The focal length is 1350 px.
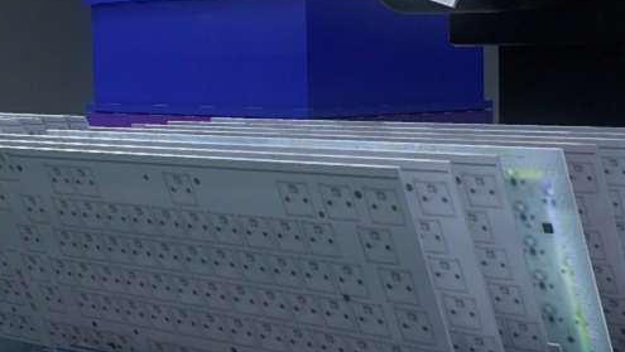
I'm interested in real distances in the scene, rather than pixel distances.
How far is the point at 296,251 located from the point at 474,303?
7.9 centimetres

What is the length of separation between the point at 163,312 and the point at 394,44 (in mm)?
1897

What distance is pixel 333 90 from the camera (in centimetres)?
243.9

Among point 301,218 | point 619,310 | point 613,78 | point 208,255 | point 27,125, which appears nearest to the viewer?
point 301,218

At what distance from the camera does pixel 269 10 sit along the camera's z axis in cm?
246.6

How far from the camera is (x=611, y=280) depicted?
65.8cm

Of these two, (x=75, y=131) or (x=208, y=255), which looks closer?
(x=208, y=255)

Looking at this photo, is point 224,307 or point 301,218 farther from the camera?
point 224,307

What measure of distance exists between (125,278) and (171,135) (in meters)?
0.120

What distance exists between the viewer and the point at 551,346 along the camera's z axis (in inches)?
23.91

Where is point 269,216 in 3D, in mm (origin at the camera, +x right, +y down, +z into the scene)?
(-18, 17, 578)

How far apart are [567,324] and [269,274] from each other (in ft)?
0.495

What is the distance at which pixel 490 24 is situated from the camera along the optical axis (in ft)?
4.309

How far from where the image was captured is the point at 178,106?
268.5 cm

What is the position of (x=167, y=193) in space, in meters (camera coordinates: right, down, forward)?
(-0.066, 0.008, 0.617)

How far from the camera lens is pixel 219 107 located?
2.584 m

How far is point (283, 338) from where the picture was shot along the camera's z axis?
2.015ft
